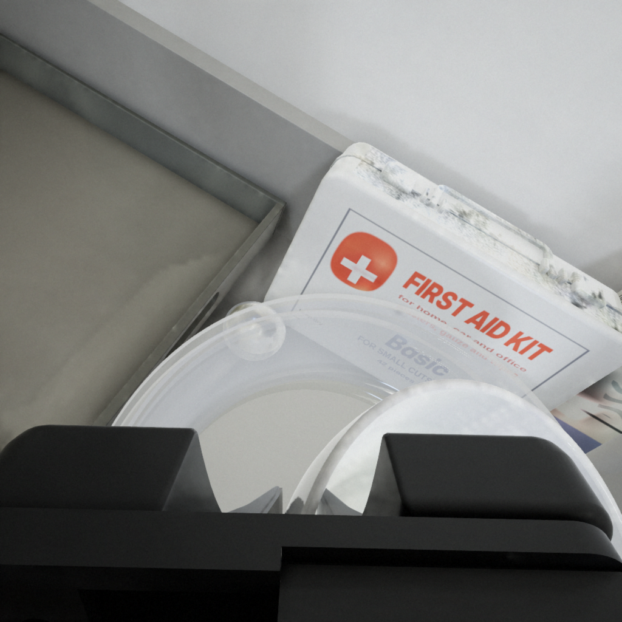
(1) camera to the spot at (149, 349) distance pls
(Unit: cm)
Solution: 28.5 centimeters.
(2) From where this photo was taken, how far away is the spot at (85, 40)? (Unit: cm)
Solution: 32.6 centimeters.
(3) For this image, is the spot at (40, 407) less than 20 centimeters away from the camera? Answer yes or no.
Solution: No.
(4) I wonder if the spot at (330, 540) is further away from the camera than the spot at (457, 47). Answer yes or no.
Solution: No.
